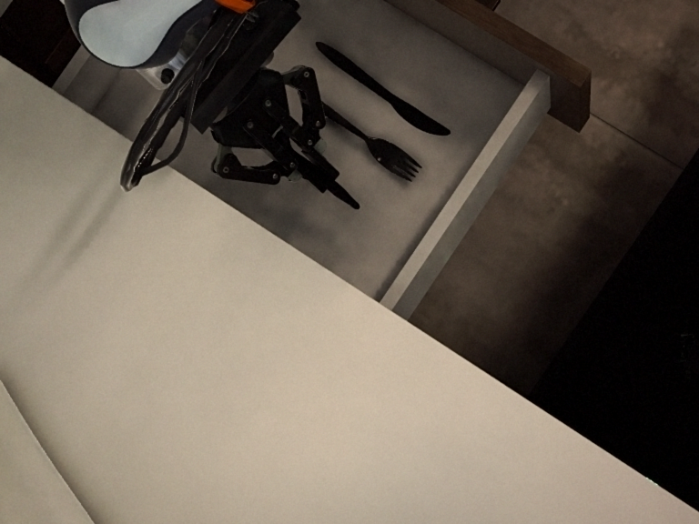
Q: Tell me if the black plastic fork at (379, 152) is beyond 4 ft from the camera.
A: yes
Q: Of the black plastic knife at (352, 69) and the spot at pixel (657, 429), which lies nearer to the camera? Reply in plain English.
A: The black plastic knife at (352, 69) sits closer.
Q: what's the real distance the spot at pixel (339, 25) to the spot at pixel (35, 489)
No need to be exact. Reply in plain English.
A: About 2 ft.
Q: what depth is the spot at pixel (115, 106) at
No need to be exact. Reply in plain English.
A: 6 ft or so.
